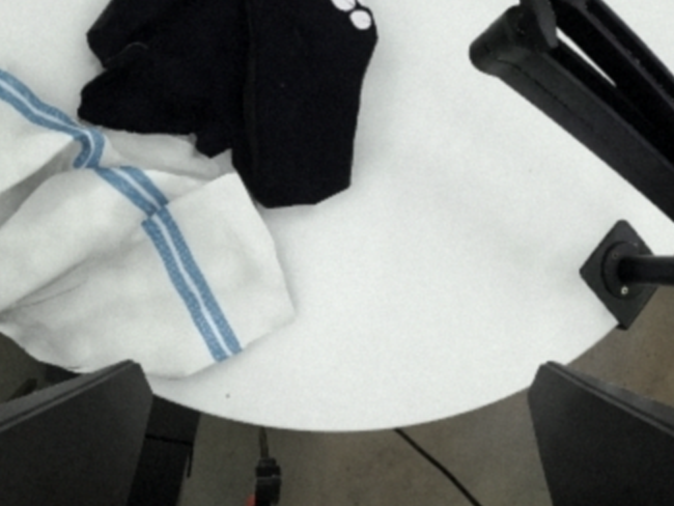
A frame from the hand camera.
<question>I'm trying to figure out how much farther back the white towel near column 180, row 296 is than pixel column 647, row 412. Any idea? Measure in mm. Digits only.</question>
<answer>385</answer>
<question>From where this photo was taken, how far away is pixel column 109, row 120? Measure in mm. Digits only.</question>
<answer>450</answer>
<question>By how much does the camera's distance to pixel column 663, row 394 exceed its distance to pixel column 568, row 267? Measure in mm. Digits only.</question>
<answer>810</answer>
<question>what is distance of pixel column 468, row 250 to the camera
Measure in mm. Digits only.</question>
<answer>506</answer>
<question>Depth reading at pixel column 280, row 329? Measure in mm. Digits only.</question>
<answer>480</answer>
